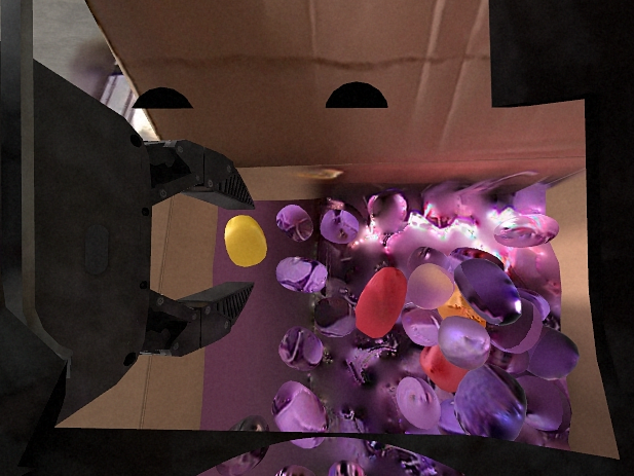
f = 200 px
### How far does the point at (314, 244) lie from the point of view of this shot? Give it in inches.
about 8.8 in

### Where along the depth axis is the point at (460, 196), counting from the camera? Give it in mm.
about 229 mm

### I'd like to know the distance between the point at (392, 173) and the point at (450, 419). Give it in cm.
about 21.0 cm

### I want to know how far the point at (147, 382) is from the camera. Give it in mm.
about 144 mm

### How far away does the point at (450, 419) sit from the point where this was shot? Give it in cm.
about 16.1 cm

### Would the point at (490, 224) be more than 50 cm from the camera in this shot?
no

